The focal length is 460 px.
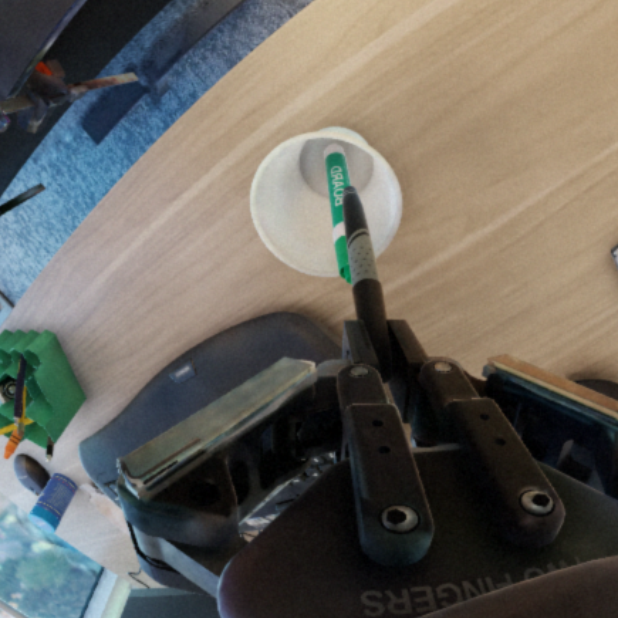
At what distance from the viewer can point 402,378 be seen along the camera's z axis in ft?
0.452

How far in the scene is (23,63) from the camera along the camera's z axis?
1.040ft

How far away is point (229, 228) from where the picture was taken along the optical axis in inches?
15.47

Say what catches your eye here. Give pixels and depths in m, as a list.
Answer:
- black mouse [33,470]: 0.661 m
- blue gum bottle [56,502]: 0.637 m
- dark marker [357,218]: 0.214 m
- green pen organizer [47,384]: 0.475 m

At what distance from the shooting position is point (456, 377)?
0.387 ft

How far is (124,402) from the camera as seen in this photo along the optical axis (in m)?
0.542

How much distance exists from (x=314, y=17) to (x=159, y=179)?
0.622ft

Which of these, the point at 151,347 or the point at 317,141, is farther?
the point at 151,347

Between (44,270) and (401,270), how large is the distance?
37.5 centimetres

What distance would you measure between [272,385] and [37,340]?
1.584 feet

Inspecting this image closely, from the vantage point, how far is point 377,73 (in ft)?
1.009

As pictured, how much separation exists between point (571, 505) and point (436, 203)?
31.4 centimetres

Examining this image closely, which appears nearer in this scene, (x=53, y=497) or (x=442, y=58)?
(x=442, y=58)

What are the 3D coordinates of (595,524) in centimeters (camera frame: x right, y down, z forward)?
(5.4, 4.1, 6.8)

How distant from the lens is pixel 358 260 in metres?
0.189

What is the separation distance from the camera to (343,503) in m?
0.079

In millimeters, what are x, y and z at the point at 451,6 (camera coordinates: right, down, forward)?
(105, -218, 271)

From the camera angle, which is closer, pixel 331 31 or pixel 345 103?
pixel 331 31
